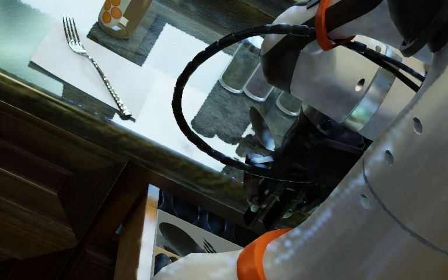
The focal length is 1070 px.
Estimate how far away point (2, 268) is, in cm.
154.3
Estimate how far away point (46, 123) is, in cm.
141.2
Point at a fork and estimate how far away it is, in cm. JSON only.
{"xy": [80, 49], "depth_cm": 151.0}
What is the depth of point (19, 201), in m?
1.47
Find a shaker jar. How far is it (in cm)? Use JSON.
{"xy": [239, 70], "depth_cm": 164.1}
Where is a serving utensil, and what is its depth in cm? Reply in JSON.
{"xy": [167, 230], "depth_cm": 147.5}
